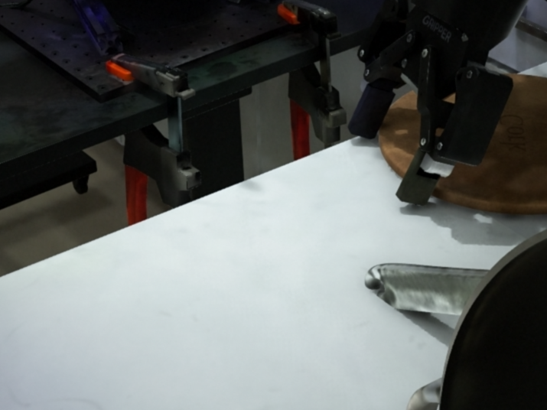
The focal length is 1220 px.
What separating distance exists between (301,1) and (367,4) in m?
0.100

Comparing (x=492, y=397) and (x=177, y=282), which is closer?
(x=492, y=397)

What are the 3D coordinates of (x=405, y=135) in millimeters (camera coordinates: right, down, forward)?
(93, -48, 855)

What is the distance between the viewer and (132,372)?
2.182ft

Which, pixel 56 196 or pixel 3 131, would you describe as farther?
pixel 56 196

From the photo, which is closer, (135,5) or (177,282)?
(177,282)

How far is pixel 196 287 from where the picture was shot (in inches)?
28.67

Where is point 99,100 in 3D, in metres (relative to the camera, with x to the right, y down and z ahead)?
(-0.177, -0.106, 1.241)

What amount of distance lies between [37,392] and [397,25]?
375 millimetres

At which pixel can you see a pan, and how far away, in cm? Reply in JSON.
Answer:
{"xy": [411, 280], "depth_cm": 68.6}

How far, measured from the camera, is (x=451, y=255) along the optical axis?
2.459ft

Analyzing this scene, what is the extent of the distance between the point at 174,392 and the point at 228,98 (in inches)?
29.94

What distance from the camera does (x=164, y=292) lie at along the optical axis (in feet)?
2.377

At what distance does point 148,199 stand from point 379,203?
1.786 meters

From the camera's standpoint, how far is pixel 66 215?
8.236 ft

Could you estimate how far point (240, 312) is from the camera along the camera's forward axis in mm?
707

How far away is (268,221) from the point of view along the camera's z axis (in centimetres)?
78.5

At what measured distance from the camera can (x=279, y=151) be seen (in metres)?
2.010
